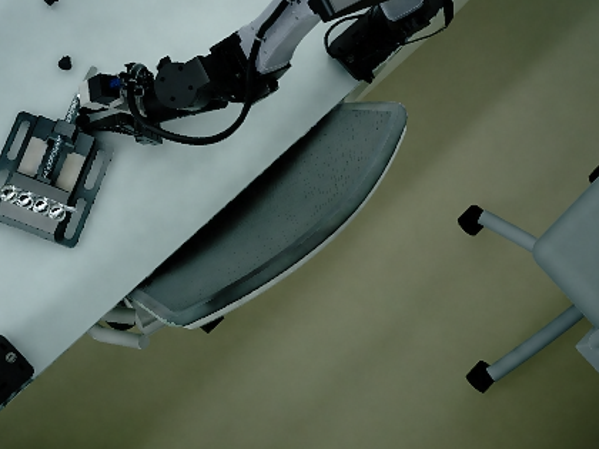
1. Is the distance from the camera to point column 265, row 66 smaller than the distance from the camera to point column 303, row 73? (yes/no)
yes
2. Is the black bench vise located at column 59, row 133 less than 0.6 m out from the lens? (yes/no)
no
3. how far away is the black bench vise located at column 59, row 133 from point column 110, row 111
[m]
0.1
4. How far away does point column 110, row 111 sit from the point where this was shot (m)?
1.5
